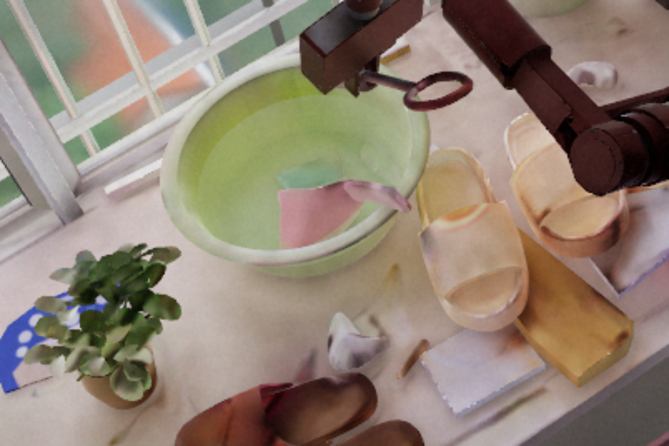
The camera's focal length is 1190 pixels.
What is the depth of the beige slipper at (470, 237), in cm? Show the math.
Actual span ≈ 12.0 cm
Opposite edges: (422, 253), (515, 224)
Apparent span = √((515 - 422)² + (253 - 224)²) = 97 px
Distance from the camera = focal length · actual span / apparent span = 1190 · 12.0 / 97 = 147.2 cm
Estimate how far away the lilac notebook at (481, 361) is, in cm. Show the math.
Actual span ≈ 12.4 cm
Opposite edges: (437, 387), (524, 337)
Apparent span = √((524 - 437)² + (387 - 337)²) = 100 px
Distance from the camera = focal length · actual span / apparent span = 1190 · 12.4 / 100 = 147.6 cm
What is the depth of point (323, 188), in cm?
151.2
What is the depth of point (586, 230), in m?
1.440
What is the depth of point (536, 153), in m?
1.480
